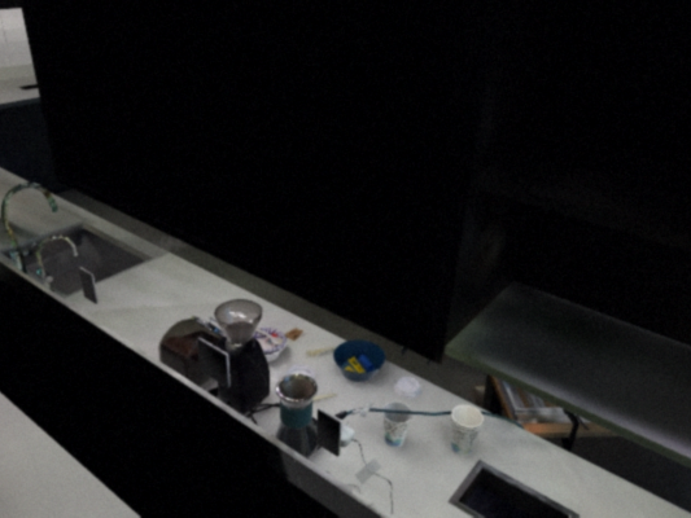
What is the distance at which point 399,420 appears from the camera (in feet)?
5.814

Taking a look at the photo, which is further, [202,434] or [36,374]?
[36,374]

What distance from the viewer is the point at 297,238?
49.24 inches

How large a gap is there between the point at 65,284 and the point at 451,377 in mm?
2086

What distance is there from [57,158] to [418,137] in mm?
1258

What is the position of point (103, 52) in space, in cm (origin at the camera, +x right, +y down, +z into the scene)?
(-58.4, -49.9, 142.8)

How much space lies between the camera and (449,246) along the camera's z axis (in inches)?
40.22

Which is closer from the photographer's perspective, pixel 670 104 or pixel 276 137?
pixel 670 104

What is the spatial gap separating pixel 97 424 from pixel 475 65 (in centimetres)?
214.2

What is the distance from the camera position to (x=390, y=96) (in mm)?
982

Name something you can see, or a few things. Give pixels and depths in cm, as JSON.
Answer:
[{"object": "dark blue bowl", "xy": [366, 346], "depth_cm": 208.0}, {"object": "metal filter", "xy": [307, 387], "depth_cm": 163.2}, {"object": "thin rectangular panel", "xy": [209, 365], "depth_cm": 165.9}]

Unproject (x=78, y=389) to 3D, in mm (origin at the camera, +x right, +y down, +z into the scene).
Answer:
(-1068, 521, 2371)

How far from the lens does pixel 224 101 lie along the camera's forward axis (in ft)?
4.038

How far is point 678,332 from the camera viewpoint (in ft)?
3.776

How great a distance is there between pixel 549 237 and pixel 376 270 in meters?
0.386

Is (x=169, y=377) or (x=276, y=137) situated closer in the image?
(x=276, y=137)

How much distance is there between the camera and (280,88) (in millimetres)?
1124

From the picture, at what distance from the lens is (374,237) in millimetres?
1119
